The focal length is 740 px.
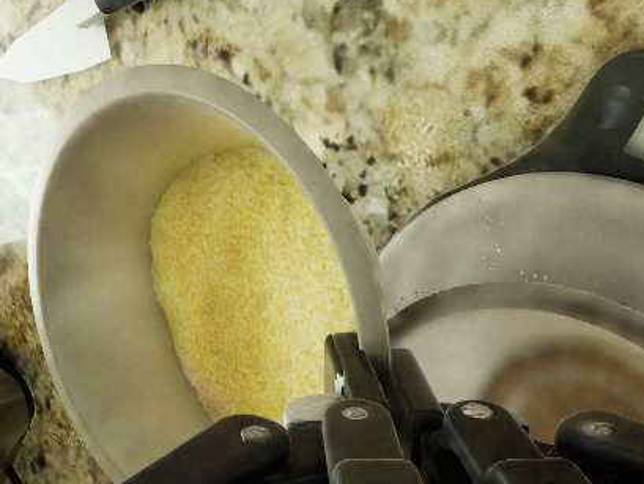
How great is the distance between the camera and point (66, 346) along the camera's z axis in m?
0.238

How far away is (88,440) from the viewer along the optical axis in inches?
9.17

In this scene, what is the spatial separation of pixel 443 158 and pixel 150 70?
0.142 meters

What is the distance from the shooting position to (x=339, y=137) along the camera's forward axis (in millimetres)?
321

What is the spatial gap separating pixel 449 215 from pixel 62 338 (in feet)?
0.457

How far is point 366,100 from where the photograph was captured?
310mm

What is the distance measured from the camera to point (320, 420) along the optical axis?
0.452ft

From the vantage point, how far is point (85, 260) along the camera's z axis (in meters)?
0.239

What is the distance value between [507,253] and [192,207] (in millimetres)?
107

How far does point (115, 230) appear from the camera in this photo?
0.786ft

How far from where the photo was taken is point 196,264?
0.759 ft

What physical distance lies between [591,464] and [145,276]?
0.550 ft

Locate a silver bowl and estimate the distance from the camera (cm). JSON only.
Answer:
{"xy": [112, 298], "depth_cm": 24.6}

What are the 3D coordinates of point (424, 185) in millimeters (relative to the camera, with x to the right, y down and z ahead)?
(40, -22, 302)

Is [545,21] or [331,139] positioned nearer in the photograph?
[545,21]

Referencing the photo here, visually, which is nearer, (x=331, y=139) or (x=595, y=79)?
(x=595, y=79)

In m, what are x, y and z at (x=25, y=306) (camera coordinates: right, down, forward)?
(-0.205, 0.044, 0.497)

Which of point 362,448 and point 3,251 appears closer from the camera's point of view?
point 362,448
